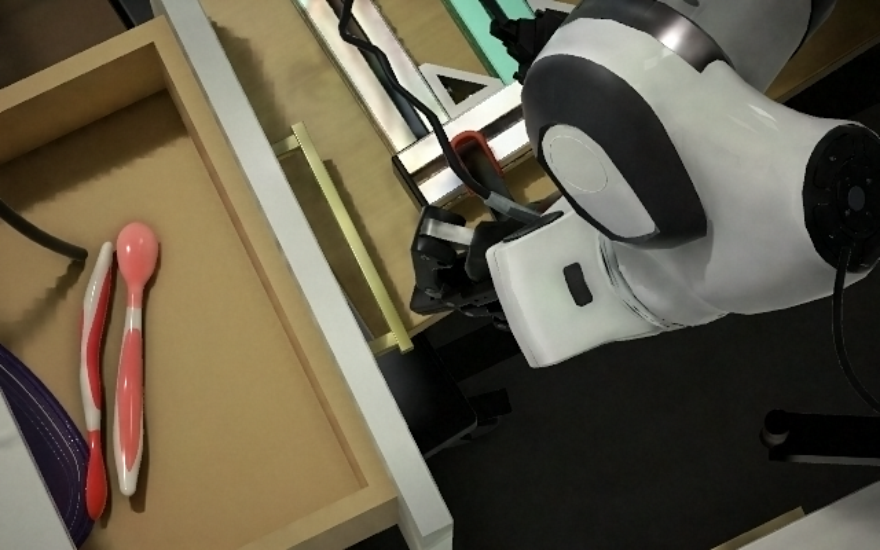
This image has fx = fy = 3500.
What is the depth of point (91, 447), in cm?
203.8
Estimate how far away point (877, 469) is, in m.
2.767
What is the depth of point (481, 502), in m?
2.761
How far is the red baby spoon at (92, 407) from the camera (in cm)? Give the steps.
Actual size ≈ 15.3 cm
Edge pixels: (90, 518), (96, 261)
Size in the image = √((96 - 90)² + (518 - 261)²) = 257 px
Depth = focal length · actual size / size in the image = 3500 · 15.3 / 257 = 208.4 cm
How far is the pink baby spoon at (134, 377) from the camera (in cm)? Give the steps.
Actual size ≈ 16.3 cm
Edge pixels: (132, 494), (138, 222)
Size in the image = √((138 - 132)² + (494 - 222)²) = 272 px
Depth = focal length · actual size / size in the image = 3500 · 16.3 / 272 = 209.7 cm
